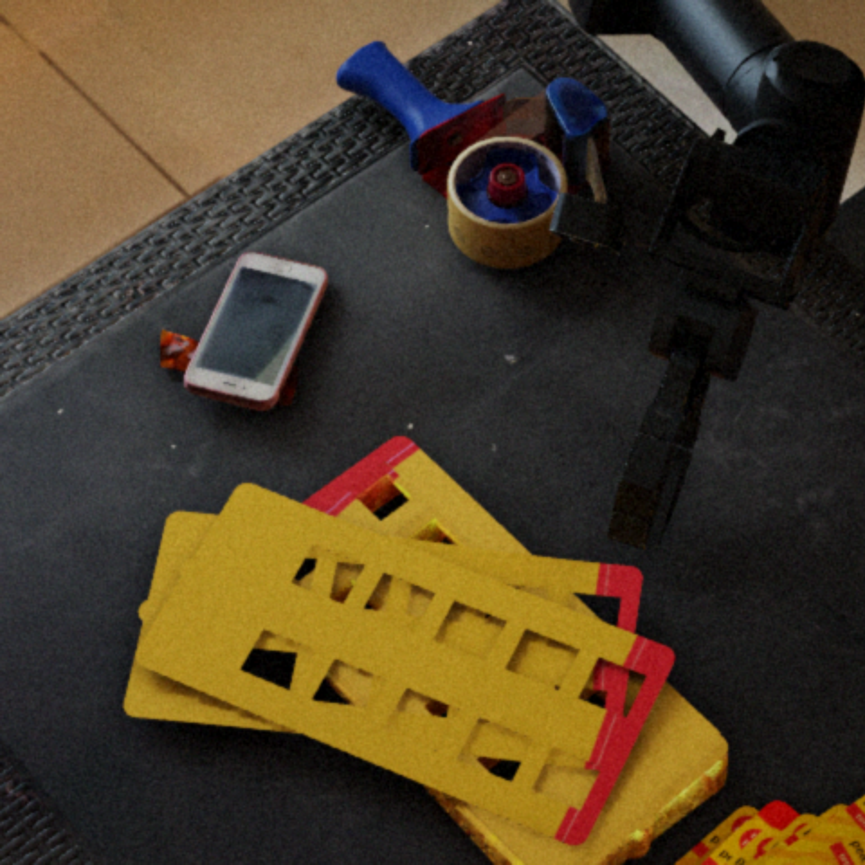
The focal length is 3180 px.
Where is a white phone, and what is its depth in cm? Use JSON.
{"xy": [235, 336], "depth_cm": 231.4}
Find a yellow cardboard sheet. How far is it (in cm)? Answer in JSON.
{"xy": [541, 577], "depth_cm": 219.7}
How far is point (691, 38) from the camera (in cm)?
230.1
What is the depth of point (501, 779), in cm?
210.6
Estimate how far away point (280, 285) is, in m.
2.348
